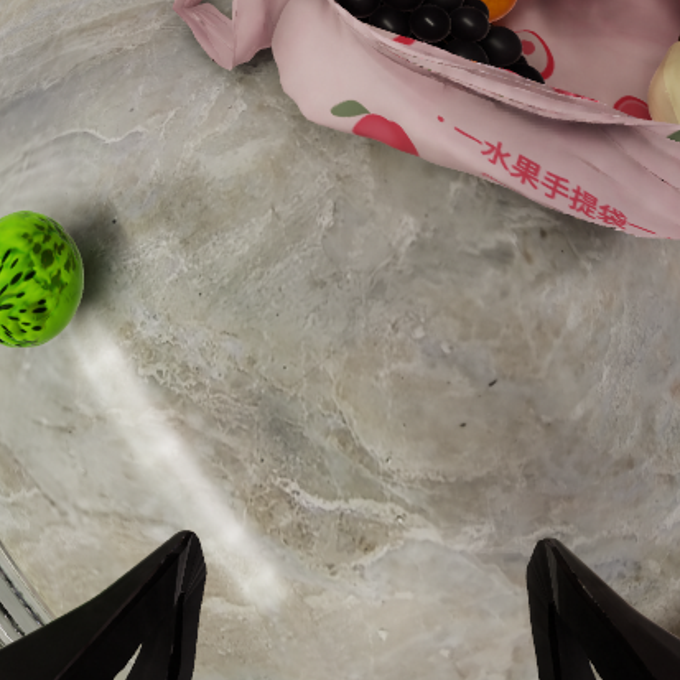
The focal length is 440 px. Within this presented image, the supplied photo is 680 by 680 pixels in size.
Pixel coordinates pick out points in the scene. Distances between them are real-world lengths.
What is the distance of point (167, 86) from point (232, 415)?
0.627 ft

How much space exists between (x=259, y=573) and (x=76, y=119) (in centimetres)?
28.5

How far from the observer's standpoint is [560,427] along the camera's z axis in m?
0.218

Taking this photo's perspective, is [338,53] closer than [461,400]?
Yes

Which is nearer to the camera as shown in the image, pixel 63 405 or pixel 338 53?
pixel 338 53

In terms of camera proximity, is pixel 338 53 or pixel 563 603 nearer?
pixel 563 603

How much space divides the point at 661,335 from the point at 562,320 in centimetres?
7.5

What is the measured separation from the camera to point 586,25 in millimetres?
221

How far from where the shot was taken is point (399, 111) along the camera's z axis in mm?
169

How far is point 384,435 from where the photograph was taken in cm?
21.7

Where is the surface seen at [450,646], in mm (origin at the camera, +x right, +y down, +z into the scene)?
(63, 183, 215)

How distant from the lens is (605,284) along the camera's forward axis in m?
0.220

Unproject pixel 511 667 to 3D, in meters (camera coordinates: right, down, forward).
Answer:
(0.106, 0.211, 0.216)

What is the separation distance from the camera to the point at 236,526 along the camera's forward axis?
21.4cm

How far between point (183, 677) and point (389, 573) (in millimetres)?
161

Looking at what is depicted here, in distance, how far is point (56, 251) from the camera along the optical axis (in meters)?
0.172

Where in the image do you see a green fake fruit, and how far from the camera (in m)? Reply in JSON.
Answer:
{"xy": [0, 295], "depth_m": 0.154}

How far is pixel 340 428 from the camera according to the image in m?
0.216
